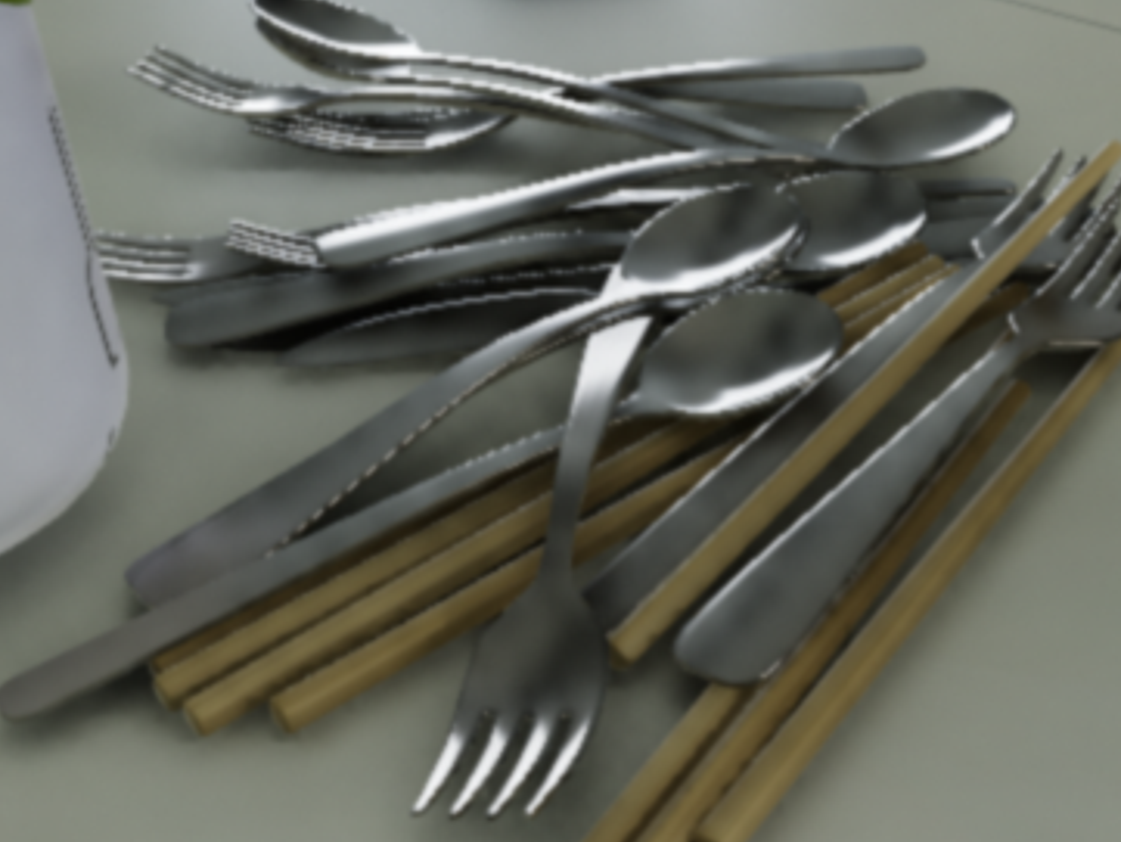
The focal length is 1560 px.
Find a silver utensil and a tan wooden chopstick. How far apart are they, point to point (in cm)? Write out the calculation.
Silver utensil: pixel (299, 299), depth ≈ 35.9 cm
Tan wooden chopstick: pixel (759, 520), depth ≈ 28.6 cm
Offset across the image ≈ 11.4 cm
Depth offset = 35.9 - 28.6 = 7.3 cm
Straight-line distance = sqrt(offset across the image^2 + depth offset^2) = sqrt(11.4^2 + 7.3^2) = 13.5 cm
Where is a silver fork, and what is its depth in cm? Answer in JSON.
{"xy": [541, 666], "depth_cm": 26.1}
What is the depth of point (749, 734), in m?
0.25
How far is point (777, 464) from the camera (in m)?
0.30
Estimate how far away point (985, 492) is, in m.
0.30
